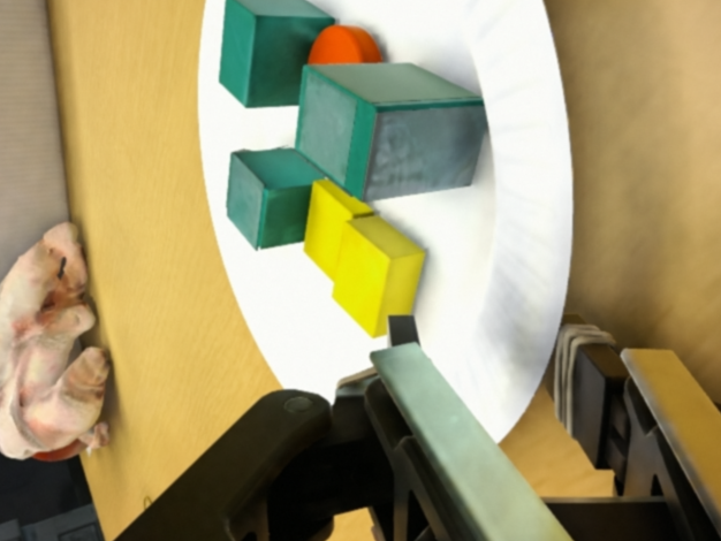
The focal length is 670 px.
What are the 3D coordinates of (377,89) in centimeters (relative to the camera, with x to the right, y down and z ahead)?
(0.4, -4.8, 17.7)

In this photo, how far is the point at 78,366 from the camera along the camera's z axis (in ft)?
2.09

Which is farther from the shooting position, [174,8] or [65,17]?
[65,17]

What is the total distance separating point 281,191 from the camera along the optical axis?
248 mm

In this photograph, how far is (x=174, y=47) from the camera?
37.6 cm

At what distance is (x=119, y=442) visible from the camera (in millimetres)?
691

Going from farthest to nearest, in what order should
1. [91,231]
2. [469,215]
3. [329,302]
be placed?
[91,231] → [329,302] → [469,215]

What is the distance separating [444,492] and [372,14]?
6.95 inches

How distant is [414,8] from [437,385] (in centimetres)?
13.9

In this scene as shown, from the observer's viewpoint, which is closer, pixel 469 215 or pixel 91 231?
pixel 469 215

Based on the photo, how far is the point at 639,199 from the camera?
6.18 inches

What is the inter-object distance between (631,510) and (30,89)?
0.65 m

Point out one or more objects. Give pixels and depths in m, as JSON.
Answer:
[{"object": "green block", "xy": [260, 218], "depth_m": 0.253}, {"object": "yellow block", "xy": [374, 248], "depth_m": 0.217}]

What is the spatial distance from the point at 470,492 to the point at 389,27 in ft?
0.56

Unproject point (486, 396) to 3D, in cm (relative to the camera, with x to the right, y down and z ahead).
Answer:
(3.5, 3.5, 18.9)

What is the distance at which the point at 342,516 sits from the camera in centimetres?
31.0

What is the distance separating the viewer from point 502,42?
6.09 inches

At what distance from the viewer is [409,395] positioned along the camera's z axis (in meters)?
0.11
